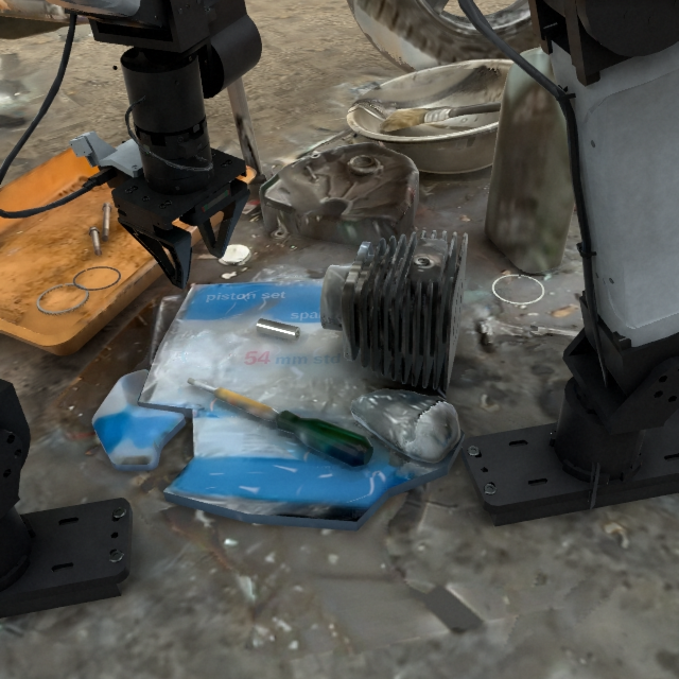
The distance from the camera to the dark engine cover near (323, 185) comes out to 93.2 centimeters.
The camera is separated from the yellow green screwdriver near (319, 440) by 60.3 centimeters.
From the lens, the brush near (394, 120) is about 107.2 centimeters away.
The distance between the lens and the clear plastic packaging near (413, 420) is 60.1 centimeters.
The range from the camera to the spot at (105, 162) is 64.2 centimeters.
